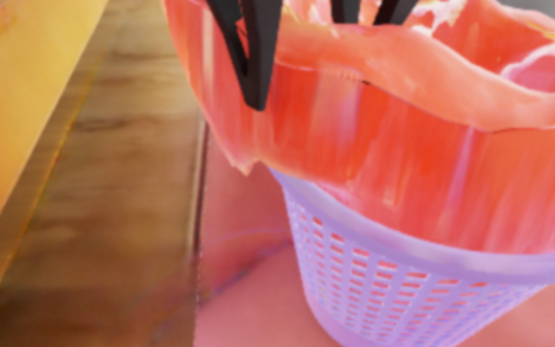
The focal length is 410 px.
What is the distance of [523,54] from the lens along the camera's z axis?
12.30 inches

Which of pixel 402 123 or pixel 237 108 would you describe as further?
pixel 237 108

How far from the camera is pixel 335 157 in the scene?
0.193 meters

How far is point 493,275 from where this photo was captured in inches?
7.33

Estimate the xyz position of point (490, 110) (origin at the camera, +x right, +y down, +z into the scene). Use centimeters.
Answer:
(9.0, -2.7, 17.4)

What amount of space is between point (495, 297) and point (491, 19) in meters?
0.218

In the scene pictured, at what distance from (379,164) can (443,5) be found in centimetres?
21.7

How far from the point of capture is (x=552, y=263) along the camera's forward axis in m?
0.184

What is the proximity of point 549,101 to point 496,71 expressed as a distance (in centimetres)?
16.7

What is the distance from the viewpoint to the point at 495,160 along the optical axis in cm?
18.0

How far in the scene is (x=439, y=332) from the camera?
0.984 ft

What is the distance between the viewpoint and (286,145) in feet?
0.654

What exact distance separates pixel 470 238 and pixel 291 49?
13.1cm

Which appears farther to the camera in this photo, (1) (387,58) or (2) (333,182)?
(2) (333,182)

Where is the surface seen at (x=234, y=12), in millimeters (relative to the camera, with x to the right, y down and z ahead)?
(-19, -71, 180)

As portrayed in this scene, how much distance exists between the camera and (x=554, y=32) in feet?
1.016

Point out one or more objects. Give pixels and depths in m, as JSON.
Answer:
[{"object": "purple plastic basket", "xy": [528, 268], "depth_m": 0.184}]

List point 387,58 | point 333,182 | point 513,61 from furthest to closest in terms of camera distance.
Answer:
point 513,61, point 333,182, point 387,58
